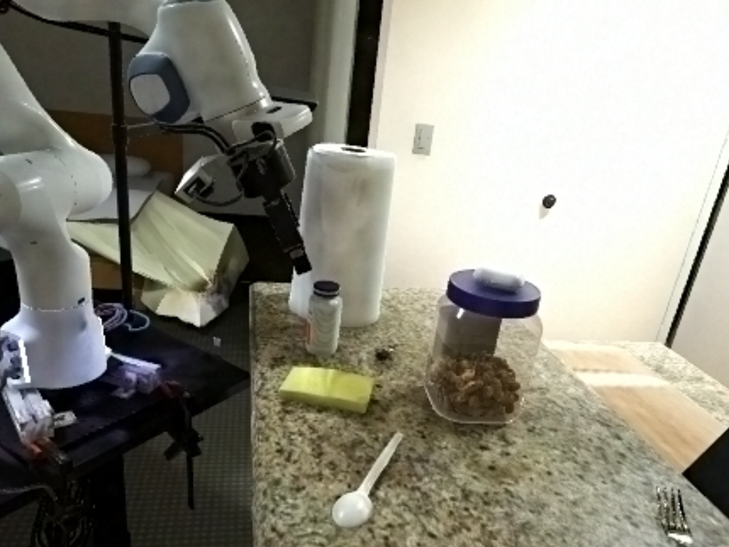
How far is the white bottle seen at (326, 319) from me, looking through this camera in centimeters? Use a full sentence.
The distance between the lens and the white bottle seen at (326, 319) is 80.3 cm.
Range to the clear tub seen at (467, 363) in centimeters? Use a full sentence.
The distance between the lens and the clear tub seen at (467, 363) is 65.9 cm.
The white plastic spoon seen at (346, 515) or the yellow green sponge seen at (299, 388): which one is nearer the camera? Use a full sentence.
The white plastic spoon seen at (346, 515) and the yellow green sponge seen at (299, 388) differ in depth, and the closer of them is the white plastic spoon.
What's the range from the camera to point (500, 447) in centimeters? Use a full sentence.
Point (500, 447) has a depth from the camera of 65.4 cm.
How far would I have to move to get from point (294, 417) to point (528, 310) in a straight line in centimeters? Use a full sentence.
As the crow flies, point (294, 417) to point (528, 310) is 30.5 cm.
Please tell me the depth of point (650, 388) as seen from the camera. Use centimeters. Use a full sentence.
In this image, the depth of point (650, 388) is roughly 104.6 cm.
How far apart, point to point, are point (133, 348) and the white plastic spoon seen at (346, 515) in centimeters? Use a full sentence.
The distance from point (133, 348) to the white plastic spoon seen at (346, 515) is 88.8 cm.
